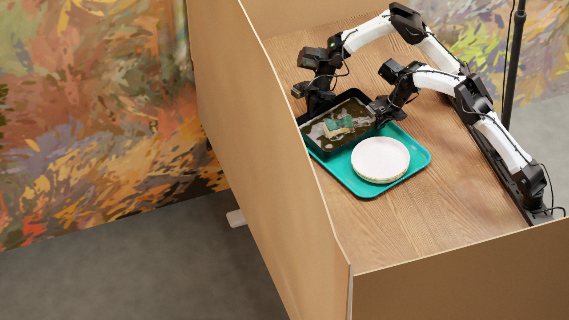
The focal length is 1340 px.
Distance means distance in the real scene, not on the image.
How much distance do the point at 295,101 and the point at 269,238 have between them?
1.866ft

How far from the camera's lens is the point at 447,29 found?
5.048m

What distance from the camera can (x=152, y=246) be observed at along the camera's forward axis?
502.2 centimetres

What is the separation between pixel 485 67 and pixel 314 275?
6.570 feet

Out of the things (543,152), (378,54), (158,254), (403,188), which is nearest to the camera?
(403,188)

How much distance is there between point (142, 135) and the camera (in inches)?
191.40

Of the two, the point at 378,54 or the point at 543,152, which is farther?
the point at 543,152

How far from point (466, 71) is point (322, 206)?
1318 millimetres

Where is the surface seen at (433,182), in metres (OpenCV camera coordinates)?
(0.468, 0.069, 4.230)

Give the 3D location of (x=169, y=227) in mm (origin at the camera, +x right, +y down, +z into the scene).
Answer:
(-437, 255, 5087)

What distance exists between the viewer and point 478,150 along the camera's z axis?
4323 mm

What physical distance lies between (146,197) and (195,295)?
46.7cm

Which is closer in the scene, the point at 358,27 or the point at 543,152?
the point at 358,27

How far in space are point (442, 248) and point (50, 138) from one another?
4.924 feet

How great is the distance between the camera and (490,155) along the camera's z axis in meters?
4.289

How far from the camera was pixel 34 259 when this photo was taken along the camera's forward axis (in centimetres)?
498.8

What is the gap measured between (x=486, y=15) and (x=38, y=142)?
5.680 ft

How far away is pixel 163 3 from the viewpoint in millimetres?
4480

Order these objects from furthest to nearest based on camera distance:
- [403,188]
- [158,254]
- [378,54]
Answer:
[158,254] → [378,54] → [403,188]

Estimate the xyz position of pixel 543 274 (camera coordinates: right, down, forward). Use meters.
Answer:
(0.646, 0.287, 3.354)

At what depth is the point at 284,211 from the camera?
3.805 metres

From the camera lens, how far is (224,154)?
451.5cm

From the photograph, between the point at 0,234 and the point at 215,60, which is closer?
the point at 215,60
